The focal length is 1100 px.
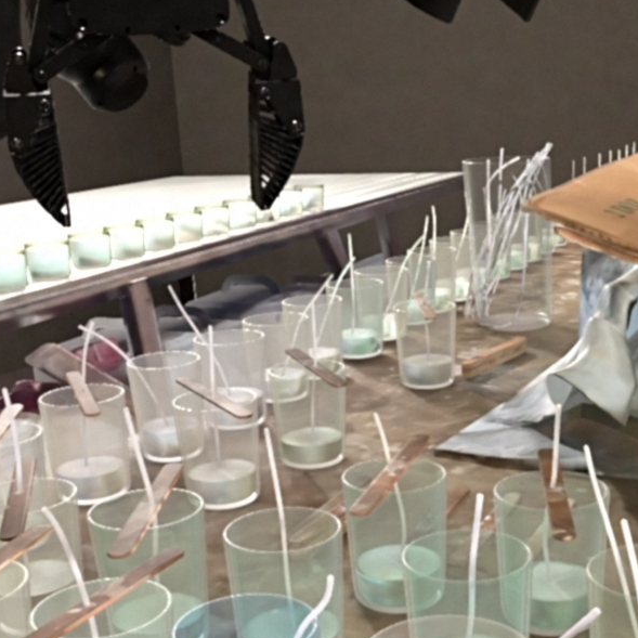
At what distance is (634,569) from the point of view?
0.367 meters

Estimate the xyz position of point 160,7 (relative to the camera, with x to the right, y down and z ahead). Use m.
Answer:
(-0.078, -0.154, 0.577)

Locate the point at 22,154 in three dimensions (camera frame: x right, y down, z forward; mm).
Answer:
(-155, -85, 599)

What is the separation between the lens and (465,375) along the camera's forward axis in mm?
1014

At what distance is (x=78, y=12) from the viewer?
1.869ft

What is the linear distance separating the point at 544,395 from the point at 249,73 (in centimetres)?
36.1

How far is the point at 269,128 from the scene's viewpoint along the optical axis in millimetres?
627

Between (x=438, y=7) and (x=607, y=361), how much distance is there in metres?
0.427

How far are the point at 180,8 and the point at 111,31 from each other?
37 mm

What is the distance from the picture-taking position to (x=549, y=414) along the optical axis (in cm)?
80.7

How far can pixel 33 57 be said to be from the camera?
1.930 feet

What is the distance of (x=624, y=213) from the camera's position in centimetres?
81.6

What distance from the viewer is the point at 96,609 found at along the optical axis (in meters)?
0.432

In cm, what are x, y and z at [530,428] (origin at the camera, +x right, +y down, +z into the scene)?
(15.8, 8.2, 81.3)

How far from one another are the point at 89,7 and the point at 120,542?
26.6 cm

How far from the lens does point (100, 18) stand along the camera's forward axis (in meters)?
0.573
